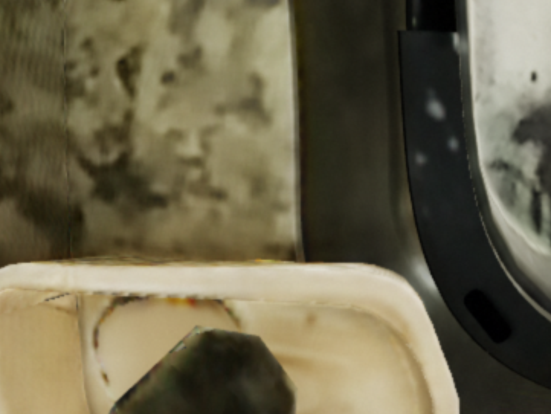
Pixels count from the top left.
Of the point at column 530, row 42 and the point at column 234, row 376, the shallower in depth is the point at column 234, row 376.
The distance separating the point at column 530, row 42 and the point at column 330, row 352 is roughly 20.2 centimetres.
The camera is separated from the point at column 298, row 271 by 12.6 centimetres.
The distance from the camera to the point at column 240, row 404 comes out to 9.0 centimetres.
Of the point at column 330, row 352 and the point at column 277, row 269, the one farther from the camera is the point at column 330, row 352.
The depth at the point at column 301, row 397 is 15.6 centimetres.
